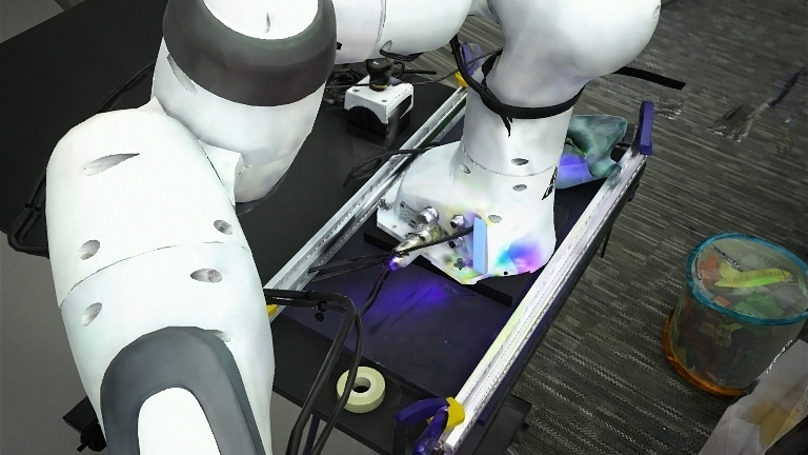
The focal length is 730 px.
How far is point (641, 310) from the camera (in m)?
1.995
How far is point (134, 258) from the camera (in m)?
0.376
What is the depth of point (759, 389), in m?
1.506
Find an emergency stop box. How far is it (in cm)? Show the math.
Position in the image: (388, 117)
Endpoints: (349, 88), (410, 112)
Size in the image = √((410 − 349)² + (112 − 88)²) = 66 px
True size ≈ 9.9 cm
Depth = focal length × true size / size in the image = 730 × 9.9 / 66 = 109.5 cm
